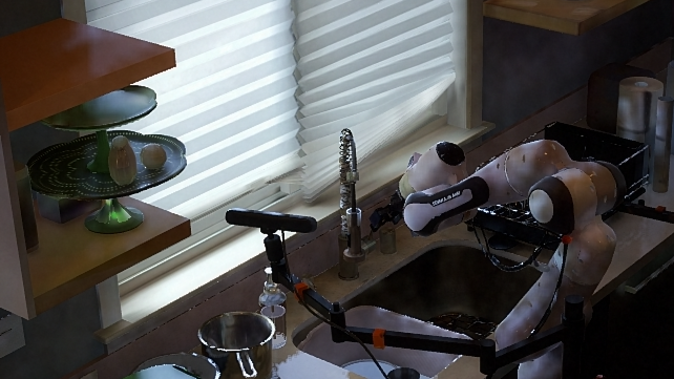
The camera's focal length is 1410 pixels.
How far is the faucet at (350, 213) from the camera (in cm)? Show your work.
Real span ≈ 32.0 cm
Opposite edges: (344, 129), (355, 263)
Span in the image = √((355 - 344)² + (263 - 129)²) = 134 px
Distance from the camera = focal length × real span / span in the image = 1410 × 32.0 / 134 = 336.7 cm
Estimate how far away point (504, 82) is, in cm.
417.3
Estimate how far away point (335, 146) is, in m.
3.694
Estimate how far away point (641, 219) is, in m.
3.918
